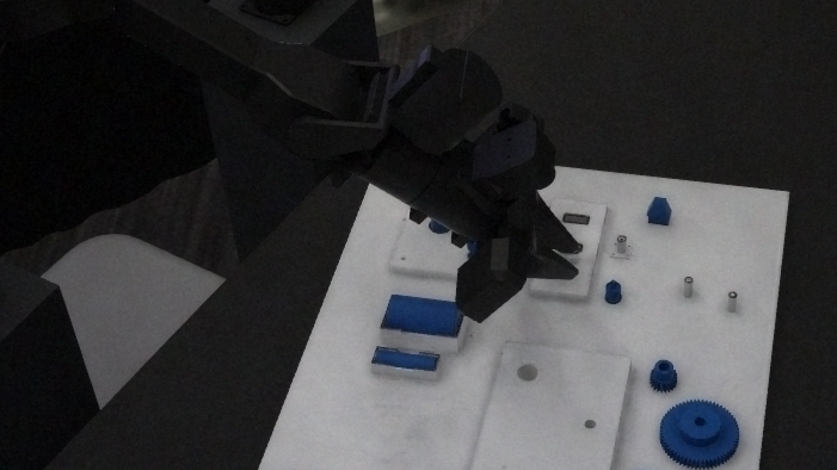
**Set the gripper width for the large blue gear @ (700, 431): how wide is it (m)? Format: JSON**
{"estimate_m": 0.06}

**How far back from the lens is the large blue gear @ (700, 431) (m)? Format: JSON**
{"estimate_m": 1.25}

